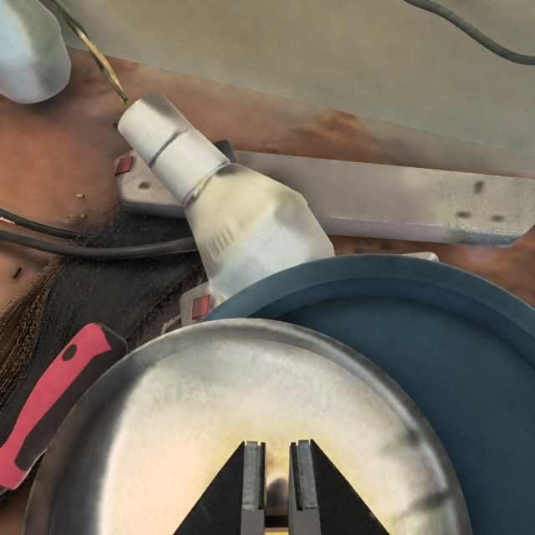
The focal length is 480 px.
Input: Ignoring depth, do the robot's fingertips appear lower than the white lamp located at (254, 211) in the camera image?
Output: yes
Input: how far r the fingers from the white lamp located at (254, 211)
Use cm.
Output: 13.8 cm
